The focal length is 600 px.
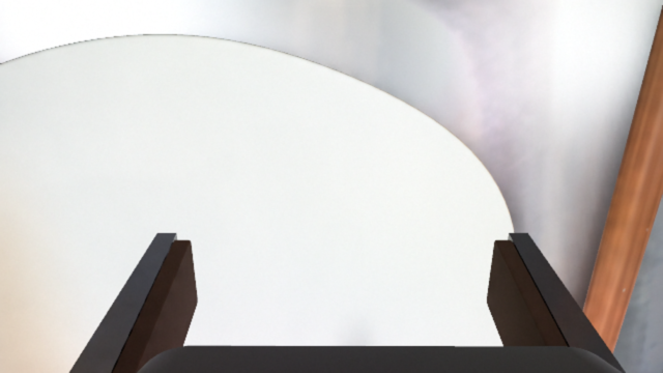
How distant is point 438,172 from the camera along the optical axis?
1.105 ft

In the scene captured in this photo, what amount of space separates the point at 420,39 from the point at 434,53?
0.035ft

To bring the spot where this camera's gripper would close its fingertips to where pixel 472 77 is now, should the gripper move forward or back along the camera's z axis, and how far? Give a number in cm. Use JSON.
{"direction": "forward", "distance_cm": 19.6}

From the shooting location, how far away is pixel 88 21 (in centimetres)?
29.3

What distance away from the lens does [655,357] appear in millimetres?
411

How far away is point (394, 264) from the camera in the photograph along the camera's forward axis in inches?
14.31

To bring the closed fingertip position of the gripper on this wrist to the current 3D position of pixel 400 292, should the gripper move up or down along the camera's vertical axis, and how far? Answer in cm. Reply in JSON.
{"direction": "down", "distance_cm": 4.9}

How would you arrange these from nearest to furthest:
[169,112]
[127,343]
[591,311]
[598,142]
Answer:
[127,343] < [169,112] < [598,142] < [591,311]

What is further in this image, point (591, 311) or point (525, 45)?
point (591, 311)

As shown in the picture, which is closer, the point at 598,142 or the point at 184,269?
the point at 184,269

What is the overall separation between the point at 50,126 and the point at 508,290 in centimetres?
27.8

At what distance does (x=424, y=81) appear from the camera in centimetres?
31.5

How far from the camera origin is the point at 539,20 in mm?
303

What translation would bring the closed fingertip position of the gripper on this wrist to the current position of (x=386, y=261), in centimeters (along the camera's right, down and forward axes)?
(3.1, 2.9, 24.3)

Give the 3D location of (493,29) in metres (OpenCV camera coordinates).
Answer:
(0.082, -0.080, 0.304)

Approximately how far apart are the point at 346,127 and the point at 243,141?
5.6 centimetres

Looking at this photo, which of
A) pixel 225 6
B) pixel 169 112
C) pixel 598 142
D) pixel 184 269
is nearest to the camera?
pixel 184 269

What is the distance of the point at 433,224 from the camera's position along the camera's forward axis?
0.352m

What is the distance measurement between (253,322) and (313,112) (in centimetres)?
14.5

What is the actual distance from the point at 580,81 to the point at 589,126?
0.092ft

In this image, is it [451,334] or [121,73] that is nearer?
[121,73]

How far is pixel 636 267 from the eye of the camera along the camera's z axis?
0.347m

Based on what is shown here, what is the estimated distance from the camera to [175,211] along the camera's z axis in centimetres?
34.0

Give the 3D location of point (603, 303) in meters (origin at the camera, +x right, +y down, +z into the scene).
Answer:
(0.164, 0.070, 0.360)

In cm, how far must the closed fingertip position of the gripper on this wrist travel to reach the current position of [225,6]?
21.0

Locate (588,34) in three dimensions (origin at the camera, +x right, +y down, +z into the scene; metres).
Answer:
(0.132, -0.078, 0.308)

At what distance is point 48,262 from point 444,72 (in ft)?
0.824
